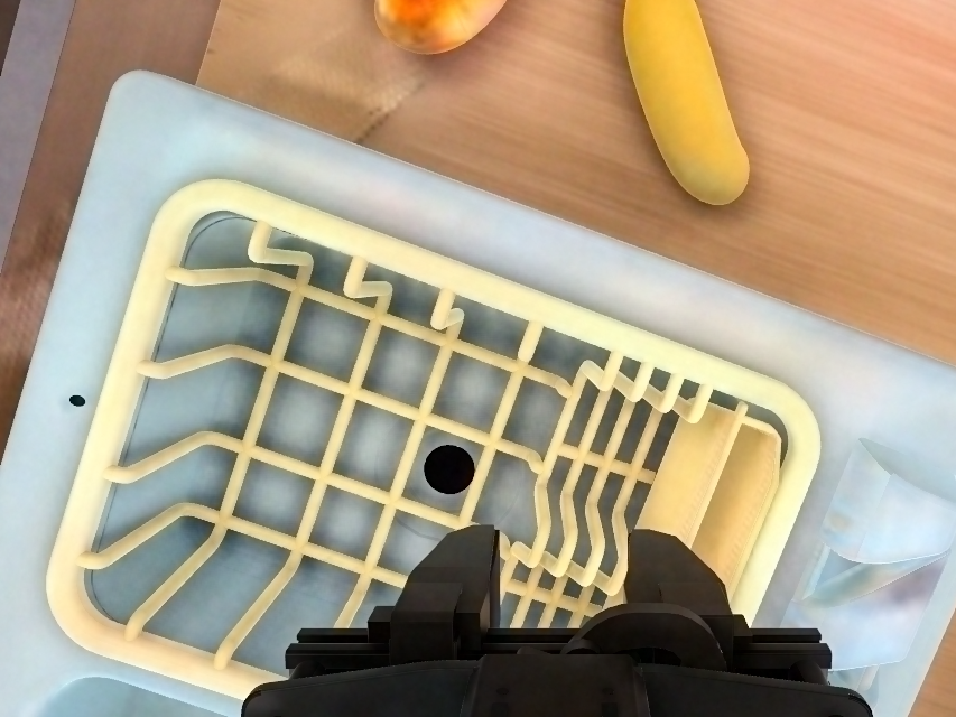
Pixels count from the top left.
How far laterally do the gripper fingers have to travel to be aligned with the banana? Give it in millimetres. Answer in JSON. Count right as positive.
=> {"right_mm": 42}
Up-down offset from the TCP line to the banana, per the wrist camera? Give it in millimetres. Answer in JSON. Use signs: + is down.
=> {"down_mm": -112}
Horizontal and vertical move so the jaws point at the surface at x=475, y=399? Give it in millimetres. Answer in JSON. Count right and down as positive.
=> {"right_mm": -30, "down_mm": -25}
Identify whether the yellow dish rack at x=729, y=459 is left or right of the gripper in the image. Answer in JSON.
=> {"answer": "right"}
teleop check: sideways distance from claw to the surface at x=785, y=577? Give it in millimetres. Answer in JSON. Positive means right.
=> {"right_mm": 62}
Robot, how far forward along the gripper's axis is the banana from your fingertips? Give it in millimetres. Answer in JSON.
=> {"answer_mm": 88}
